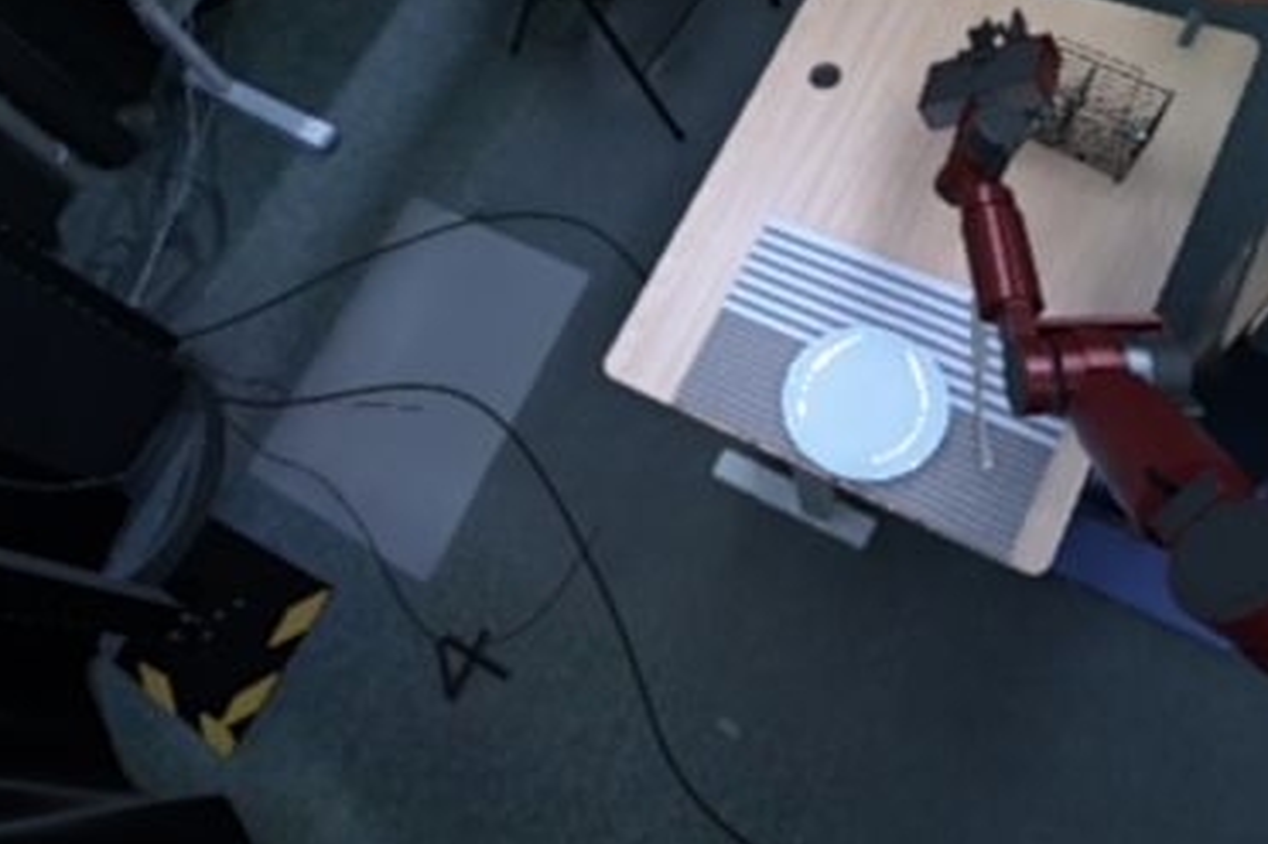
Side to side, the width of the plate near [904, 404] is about 0.7 ft.
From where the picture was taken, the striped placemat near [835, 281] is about 4.6 ft away.
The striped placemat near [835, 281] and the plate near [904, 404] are 0.6 ft apart.
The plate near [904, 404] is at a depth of 4.3 ft.
